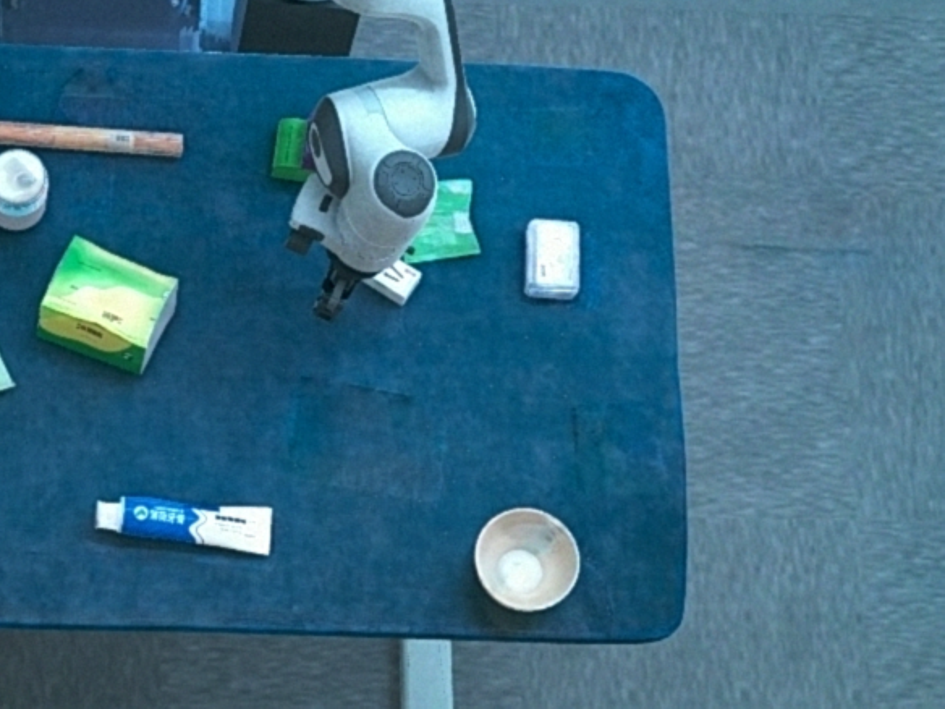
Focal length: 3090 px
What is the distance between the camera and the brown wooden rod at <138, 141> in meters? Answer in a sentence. The brown wooden rod at <138, 141> has a depth from the camera of 3.66 m.
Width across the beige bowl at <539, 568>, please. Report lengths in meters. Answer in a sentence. Side to side, the width of the beige bowl at <539, 568> is about 0.12 m.
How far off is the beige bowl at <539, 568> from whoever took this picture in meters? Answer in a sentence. From where the picture was taken, the beige bowl at <539, 568> is about 3.54 m away.
